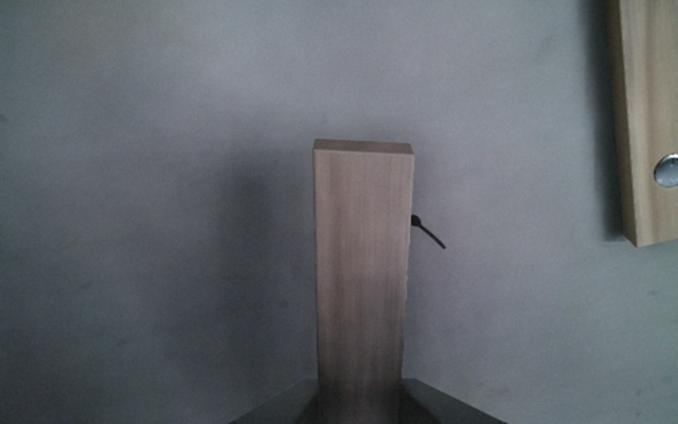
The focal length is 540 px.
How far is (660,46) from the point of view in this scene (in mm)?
110

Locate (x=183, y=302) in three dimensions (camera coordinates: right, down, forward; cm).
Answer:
(-4.2, 2.4, 14.5)

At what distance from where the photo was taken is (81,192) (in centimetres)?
13.3

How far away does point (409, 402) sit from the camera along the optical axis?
101 mm

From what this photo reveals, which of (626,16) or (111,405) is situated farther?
(111,405)

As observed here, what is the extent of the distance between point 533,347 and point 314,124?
3.38 inches

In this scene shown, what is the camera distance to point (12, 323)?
149mm

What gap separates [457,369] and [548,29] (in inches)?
3.62

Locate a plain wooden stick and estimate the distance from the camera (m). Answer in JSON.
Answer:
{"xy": [372, 306], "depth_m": 0.105}

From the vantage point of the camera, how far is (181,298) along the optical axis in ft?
0.475

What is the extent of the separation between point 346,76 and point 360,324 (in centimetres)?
5.4

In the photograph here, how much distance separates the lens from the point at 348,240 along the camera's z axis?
10.0 centimetres

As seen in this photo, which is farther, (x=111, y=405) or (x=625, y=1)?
(x=111, y=405)

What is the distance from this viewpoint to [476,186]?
0.427 ft

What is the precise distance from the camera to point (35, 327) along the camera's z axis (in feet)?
0.490

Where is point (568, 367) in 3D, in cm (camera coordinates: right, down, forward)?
(6.4, 4.3, 15.2)

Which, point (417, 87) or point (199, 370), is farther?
point (199, 370)

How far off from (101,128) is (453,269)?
92mm
